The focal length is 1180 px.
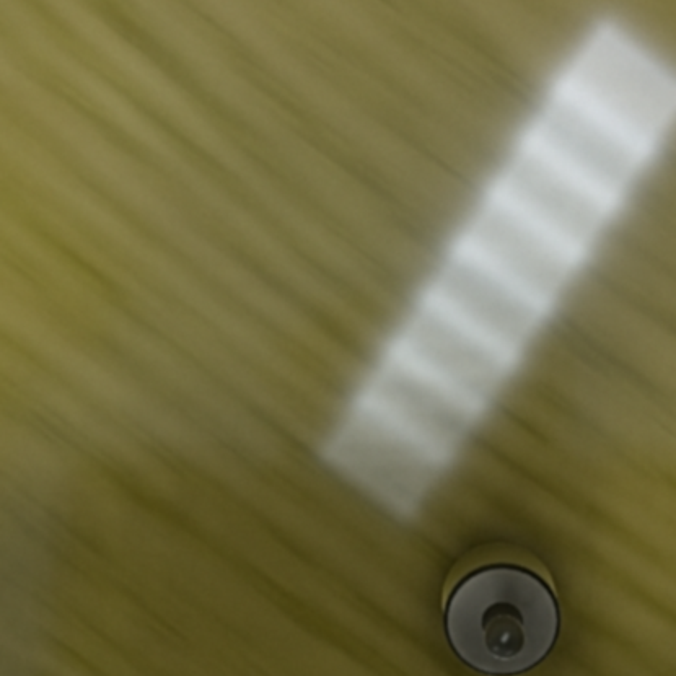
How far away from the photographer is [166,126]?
14.9 cm

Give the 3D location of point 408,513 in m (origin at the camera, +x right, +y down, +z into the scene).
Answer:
(0.009, 0.023, 0.154)

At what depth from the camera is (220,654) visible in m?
0.16

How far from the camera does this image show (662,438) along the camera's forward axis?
0.15 meters

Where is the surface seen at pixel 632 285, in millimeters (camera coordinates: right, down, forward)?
(37, -7, 147)

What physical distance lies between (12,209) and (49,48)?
0.02m

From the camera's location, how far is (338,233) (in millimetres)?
149

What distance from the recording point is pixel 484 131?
14.6cm

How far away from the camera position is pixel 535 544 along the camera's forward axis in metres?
0.15

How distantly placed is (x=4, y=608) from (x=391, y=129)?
8.0 cm

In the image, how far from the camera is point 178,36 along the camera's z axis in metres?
0.15

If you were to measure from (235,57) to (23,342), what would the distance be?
0.04m

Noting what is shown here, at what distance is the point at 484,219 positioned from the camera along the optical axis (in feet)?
0.48
